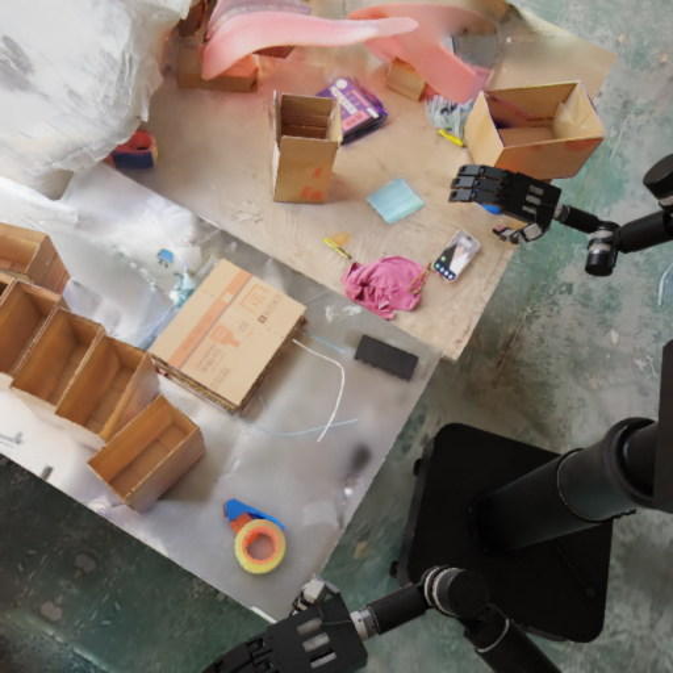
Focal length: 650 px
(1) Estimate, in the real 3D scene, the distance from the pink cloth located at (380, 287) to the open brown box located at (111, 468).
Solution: The direct distance between the pink cloth located at (380, 287) and the open brown box located at (111, 468) works out to 0.85 metres.
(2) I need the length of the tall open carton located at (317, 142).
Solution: A ruler laid along the tall open carton located at (317, 142) would read about 0.31 metres.
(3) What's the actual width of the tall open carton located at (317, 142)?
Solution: Measured across, the tall open carton located at (317, 142) comes to 0.17 metres.
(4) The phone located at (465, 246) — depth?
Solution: The range from the camera to the phone located at (465, 246) is 1.93 metres.
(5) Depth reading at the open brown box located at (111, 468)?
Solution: The open brown box located at (111, 468) sits 1.45 metres from the camera.
